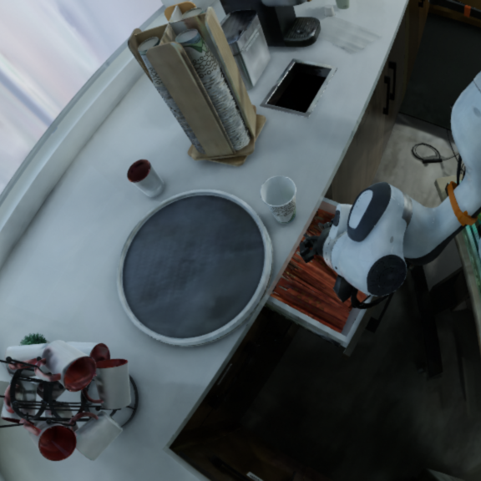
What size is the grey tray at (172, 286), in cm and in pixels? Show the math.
Physical span ~ 45.7 cm
Edges: (136, 326), (253, 209)
Span in the image = sqrt((253 - 136)**2 + (326 - 209)**2) = 165 px
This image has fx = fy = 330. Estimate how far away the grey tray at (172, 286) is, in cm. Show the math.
Distance = focal length * physical span / span in the image = 330 * 45.7 / 165 = 91.4 cm
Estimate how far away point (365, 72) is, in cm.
97.5
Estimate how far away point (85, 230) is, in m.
1.167
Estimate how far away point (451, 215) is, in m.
0.416
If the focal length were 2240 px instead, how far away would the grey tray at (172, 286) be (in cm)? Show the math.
Distance = focal length * physical span / span in the image = 2240 * 45.7 / 165 = 620.4 cm
